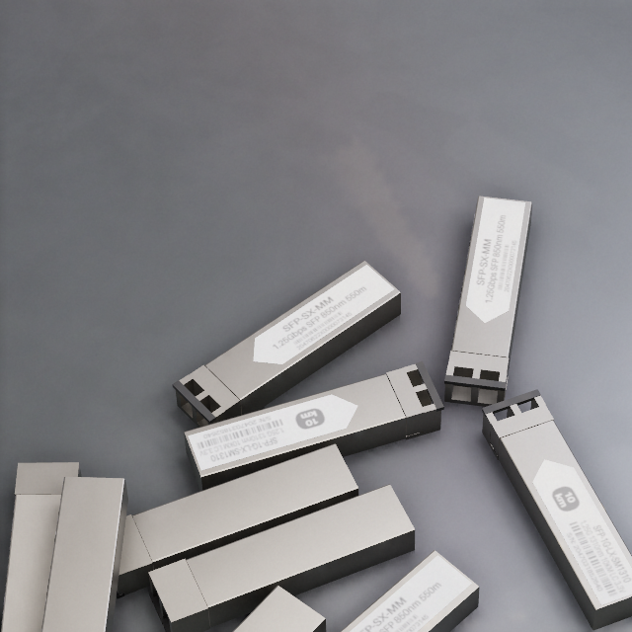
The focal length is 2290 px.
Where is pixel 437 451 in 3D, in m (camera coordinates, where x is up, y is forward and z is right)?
(-0.031, 0.517, 0.028)

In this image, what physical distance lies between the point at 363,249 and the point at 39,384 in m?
0.09

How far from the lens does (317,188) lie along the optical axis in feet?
1.86

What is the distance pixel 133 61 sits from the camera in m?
0.60

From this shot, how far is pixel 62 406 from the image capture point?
0.53 m

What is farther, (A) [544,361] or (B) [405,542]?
(A) [544,361]

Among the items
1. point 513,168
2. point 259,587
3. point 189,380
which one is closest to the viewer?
point 259,587

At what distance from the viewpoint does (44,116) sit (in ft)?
1.92

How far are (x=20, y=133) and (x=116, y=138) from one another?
0.97 inches

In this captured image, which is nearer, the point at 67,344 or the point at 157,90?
the point at 67,344

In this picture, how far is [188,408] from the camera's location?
1.720 ft

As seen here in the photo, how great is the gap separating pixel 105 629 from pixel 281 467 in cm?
5.9

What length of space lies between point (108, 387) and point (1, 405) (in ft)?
0.08

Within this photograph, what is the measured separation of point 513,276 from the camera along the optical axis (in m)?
0.54

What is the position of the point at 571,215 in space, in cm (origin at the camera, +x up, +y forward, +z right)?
(2.5, 56.0, 6.3)

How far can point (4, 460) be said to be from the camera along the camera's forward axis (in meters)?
0.52

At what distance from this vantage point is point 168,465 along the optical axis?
1.694 ft

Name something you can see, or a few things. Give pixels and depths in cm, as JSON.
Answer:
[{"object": "transceiver", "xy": [485, 269], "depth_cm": 53.9}]
